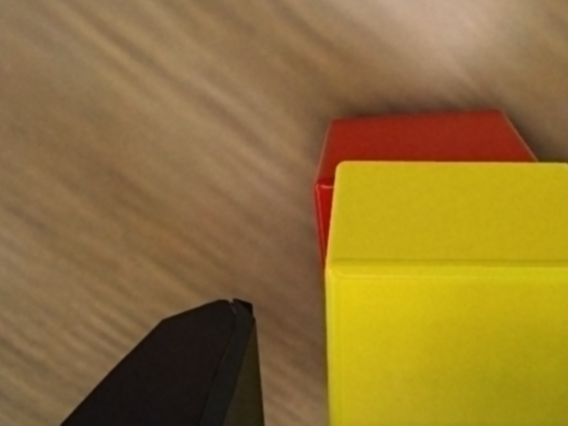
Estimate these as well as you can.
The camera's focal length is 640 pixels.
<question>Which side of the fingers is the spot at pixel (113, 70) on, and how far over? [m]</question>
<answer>left 0.055 metres</answer>
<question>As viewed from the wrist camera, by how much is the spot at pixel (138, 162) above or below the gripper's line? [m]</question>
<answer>up 0.016 metres</answer>
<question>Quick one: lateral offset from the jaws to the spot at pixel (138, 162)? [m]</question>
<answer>left 0.053 metres</answer>
